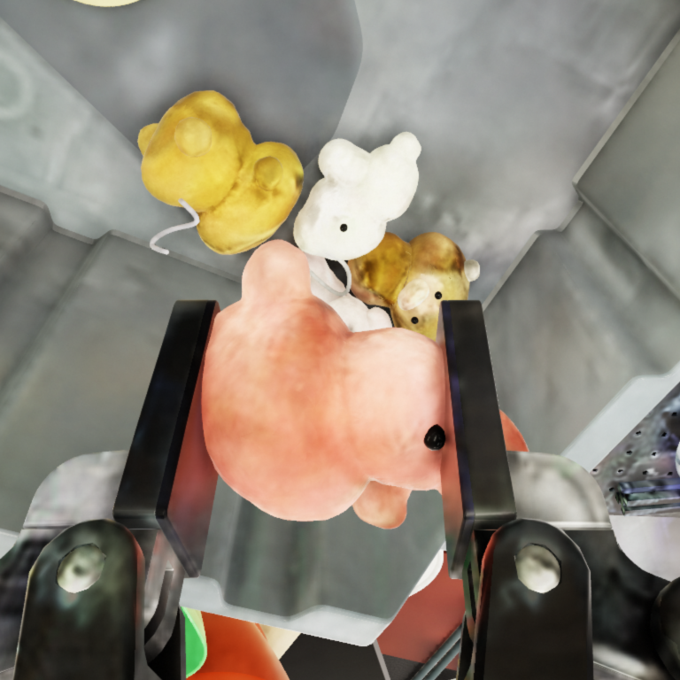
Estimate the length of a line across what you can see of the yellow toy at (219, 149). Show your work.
True size ≈ 7.0 cm
Edges: (213, 90), (230, 254)
Apparent size = √((230 − 213)² + (254 − 90)²) = 165 px
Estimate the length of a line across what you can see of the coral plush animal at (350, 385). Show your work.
True size ≈ 3.6 cm
Edges: (203, 372), (445, 394)
Apparent size = √((445 − 203)² + (394 − 372)²) = 243 px
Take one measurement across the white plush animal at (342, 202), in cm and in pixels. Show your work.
True size ≈ 3.8 cm
Edges: (310, 191), (390, 220)
Apparent size = √((390 − 310)² + (220 − 191)²) = 85 px
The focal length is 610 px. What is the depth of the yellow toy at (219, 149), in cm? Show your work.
Distance = focal length × true size / apparent size = 610 × 7.0 / 165 = 25.9 cm
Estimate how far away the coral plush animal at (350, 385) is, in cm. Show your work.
Distance = focal length × true size / apparent size = 610 × 3.6 / 243 = 9.0 cm
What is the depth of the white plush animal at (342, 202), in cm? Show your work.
Distance = focal length × true size / apparent size = 610 × 3.8 / 85 = 27.3 cm
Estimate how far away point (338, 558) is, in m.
0.22
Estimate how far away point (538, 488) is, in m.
0.08
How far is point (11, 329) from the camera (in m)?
0.25
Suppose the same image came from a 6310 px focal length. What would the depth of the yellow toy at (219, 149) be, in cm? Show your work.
Distance = focal length × true size / apparent size = 6310 × 7.0 / 165 = 267.7 cm
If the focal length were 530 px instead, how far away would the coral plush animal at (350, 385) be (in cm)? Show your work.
Distance = focal length × true size / apparent size = 530 × 3.6 / 243 = 7.9 cm
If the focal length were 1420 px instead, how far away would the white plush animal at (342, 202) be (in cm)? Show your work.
Distance = focal length × true size / apparent size = 1420 × 3.8 / 85 = 63.5 cm
